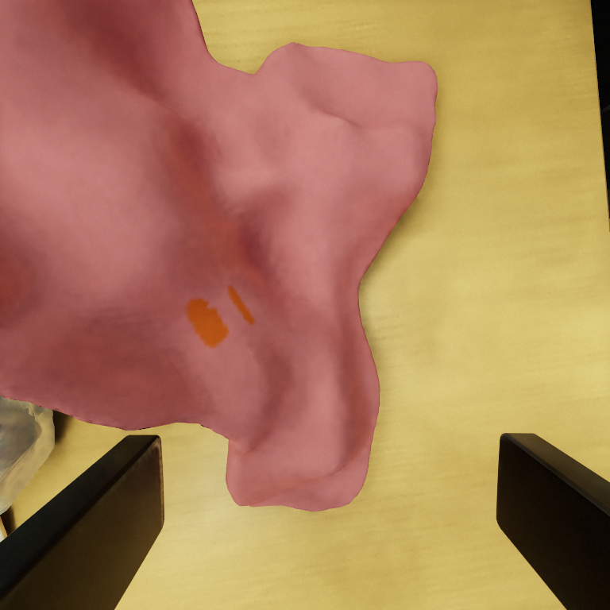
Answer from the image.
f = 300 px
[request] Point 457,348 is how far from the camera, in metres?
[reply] ~0.142 m
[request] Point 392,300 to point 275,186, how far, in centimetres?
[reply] ~7.4 cm
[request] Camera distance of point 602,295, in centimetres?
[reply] ~14.4 cm
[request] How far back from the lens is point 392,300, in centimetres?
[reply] ~13.9 cm
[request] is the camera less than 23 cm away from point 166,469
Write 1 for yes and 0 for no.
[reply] 1
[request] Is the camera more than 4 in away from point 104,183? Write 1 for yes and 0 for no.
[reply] 0
